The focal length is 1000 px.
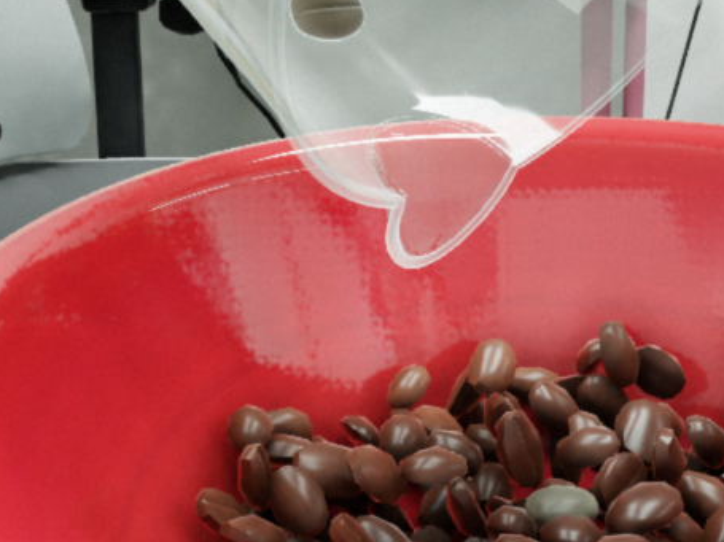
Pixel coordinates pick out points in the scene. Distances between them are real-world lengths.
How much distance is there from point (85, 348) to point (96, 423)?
0.037 feet

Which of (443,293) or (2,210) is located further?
(2,210)

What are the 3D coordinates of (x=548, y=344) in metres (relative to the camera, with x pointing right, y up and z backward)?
(0.034, -0.014, -0.187)

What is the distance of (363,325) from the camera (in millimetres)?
181

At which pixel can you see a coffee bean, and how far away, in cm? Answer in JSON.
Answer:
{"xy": [330, 11], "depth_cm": 14.1}

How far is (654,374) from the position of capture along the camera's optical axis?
0.173 metres

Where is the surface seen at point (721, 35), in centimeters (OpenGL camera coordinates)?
(65.9, 43.2, -186.3)

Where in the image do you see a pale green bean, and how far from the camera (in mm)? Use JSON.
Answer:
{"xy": [559, 506], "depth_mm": 141}

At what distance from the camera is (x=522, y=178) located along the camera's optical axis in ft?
0.621

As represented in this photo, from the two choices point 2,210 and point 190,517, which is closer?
point 190,517

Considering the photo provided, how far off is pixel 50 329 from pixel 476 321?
3.29 inches

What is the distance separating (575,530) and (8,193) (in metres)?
1.240

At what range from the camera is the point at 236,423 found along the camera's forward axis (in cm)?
15.4

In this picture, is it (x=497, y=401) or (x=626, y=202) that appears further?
(x=626, y=202)

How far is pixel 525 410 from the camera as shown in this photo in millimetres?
186

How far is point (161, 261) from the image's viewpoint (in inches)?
6.22

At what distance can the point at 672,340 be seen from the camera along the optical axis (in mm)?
181

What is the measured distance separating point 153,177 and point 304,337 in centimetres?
3.8

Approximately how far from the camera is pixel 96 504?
123 mm
